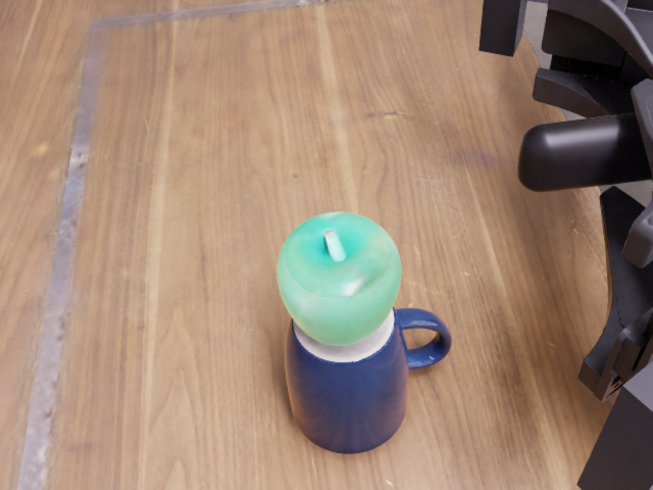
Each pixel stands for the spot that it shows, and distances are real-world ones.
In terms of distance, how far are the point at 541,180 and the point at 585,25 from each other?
0.409 ft

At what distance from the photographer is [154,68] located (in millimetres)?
794

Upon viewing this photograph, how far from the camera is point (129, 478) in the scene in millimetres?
494

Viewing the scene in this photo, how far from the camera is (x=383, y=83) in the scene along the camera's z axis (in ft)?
2.471

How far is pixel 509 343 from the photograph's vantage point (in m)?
0.543

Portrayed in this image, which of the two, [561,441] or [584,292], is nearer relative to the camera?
[561,441]

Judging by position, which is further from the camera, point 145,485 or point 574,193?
point 574,193

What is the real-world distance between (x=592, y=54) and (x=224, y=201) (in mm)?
340

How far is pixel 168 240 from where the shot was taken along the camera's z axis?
0.631 m

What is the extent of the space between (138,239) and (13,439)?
0.195m

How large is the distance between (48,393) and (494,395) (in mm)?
330

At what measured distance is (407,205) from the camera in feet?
2.100

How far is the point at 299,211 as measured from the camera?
64.3 centimetres

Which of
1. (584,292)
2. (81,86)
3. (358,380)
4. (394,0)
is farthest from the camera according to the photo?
(394,0)

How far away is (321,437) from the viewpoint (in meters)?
0.483

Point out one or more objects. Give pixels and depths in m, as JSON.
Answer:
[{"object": "mug", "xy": [334, 412], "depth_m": 0.451}, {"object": "green apple", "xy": [356, 276], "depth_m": 0.375}]

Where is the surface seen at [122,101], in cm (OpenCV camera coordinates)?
(-21.5, -15.1, 76.0)

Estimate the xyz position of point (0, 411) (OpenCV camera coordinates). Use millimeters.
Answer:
(-241, 123, 533)
